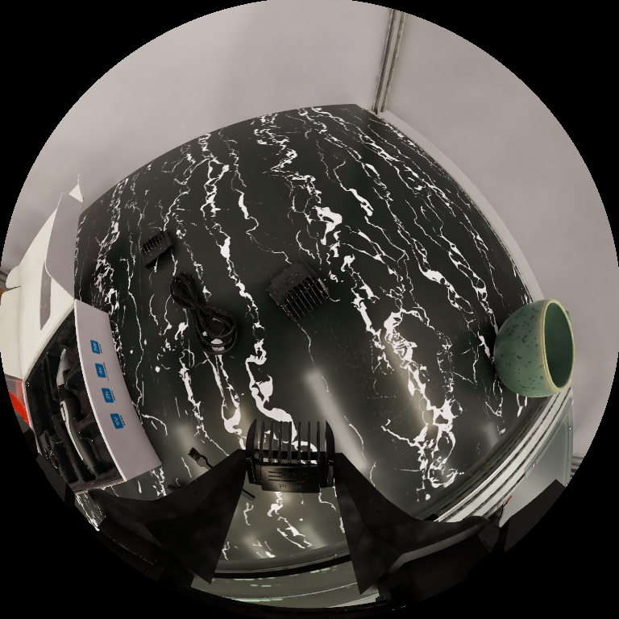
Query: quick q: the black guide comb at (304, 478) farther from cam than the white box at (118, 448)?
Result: no
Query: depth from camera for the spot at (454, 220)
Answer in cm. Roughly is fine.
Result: Its depth is about 25 centimetres.
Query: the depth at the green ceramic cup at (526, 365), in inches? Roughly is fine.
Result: Around 5 inches.
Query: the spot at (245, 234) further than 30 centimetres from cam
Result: no
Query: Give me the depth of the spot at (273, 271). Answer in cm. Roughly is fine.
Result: Its depth is about 22 centimetres.
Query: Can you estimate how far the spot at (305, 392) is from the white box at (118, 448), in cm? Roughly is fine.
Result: Somewhere around 20 centimetres.
